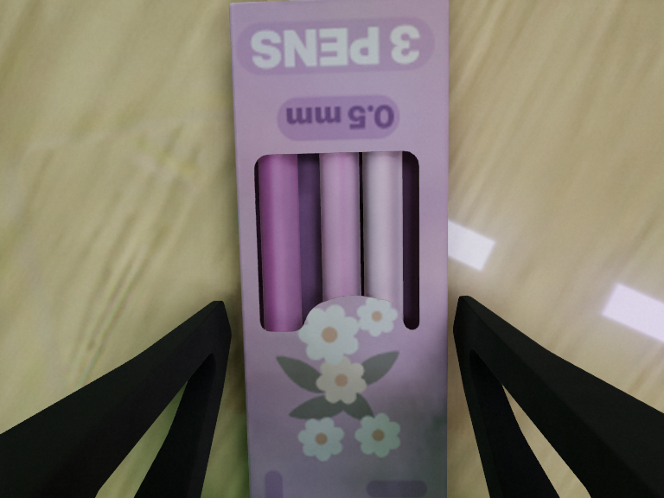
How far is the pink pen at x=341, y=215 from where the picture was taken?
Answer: That's 0.105 m.
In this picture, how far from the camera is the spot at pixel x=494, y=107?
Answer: Approximately 0.116 m.
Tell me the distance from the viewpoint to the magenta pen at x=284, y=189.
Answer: That's 0.105 m.
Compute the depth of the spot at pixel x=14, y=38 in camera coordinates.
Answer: It's about 0.118 m away.
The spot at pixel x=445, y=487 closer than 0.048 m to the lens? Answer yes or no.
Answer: No.
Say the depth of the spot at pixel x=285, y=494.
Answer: I'd say 0.110 m.
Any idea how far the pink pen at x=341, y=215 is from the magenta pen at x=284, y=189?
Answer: Roughly 0.017 m in a straight line.
